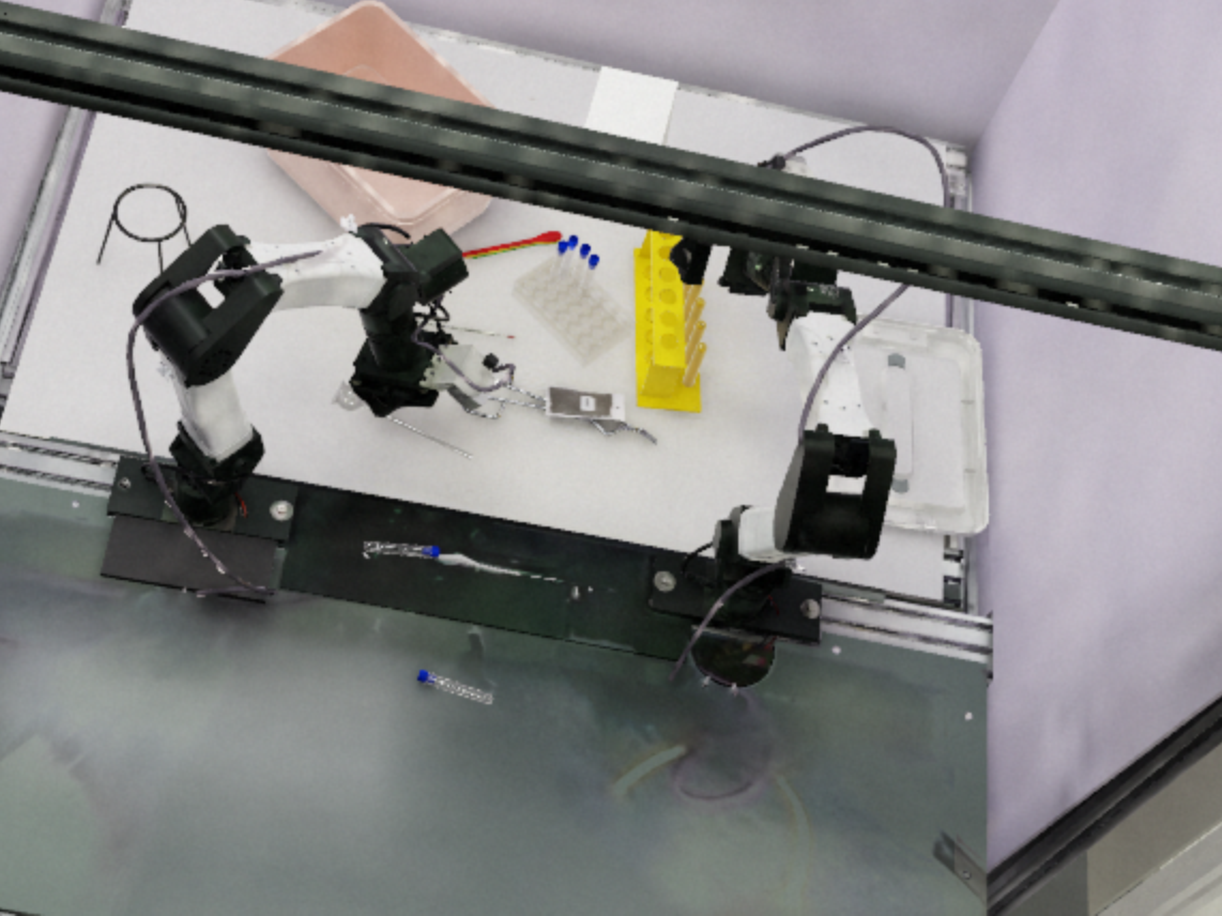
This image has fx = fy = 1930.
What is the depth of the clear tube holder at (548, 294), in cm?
238.7
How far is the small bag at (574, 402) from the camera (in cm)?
226.8
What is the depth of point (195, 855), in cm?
194.7
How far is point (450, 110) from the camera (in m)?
1.206
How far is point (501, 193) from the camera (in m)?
1.223
